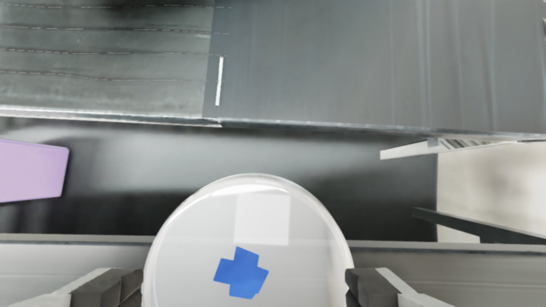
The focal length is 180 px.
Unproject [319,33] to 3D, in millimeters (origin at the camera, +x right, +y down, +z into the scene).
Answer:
(27, -70, 105)

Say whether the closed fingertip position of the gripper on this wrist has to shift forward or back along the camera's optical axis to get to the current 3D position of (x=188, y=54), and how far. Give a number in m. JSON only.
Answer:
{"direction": "forward", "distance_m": 0.034}

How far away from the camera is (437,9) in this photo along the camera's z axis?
107 millimetres

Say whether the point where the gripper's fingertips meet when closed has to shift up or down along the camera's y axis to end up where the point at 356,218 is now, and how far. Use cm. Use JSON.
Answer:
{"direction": "down", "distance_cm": 3.6}

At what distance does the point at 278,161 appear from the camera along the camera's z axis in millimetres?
251

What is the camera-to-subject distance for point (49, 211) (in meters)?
0.240

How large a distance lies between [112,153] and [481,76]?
0.373 meters

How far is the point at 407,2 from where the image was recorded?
0.108 meters

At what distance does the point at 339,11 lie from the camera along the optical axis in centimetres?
10.7

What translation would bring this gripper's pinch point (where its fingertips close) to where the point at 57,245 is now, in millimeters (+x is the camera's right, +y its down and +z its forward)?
(-95, -6, 20)

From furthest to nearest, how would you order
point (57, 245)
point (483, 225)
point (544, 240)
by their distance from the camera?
1. point (483, 225)
2. point (544, 240)
3. point (57, 245)

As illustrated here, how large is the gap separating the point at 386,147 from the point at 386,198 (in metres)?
0.070

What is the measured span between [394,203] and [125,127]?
1.270 feet

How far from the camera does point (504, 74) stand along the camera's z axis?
0.102 m

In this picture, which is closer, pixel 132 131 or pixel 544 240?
pixel 544 240

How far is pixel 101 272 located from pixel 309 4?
0.160 m

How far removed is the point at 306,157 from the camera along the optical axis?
0.826 feet

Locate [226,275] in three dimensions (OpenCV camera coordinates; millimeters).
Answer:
(-20, 53, 77)

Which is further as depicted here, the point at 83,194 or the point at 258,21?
the point at 83,194

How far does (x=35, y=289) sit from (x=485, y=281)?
21.8cm

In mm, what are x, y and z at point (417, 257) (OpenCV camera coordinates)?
(72, 51, 89)

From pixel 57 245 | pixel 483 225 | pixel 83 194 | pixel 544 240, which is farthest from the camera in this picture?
pixel 83 194

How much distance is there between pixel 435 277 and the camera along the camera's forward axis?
88 millimetres

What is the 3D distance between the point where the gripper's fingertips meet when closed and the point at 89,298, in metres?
0.046

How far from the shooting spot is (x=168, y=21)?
0.106 m

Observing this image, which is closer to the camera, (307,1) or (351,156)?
(307,1)

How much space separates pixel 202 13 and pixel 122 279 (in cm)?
13.4
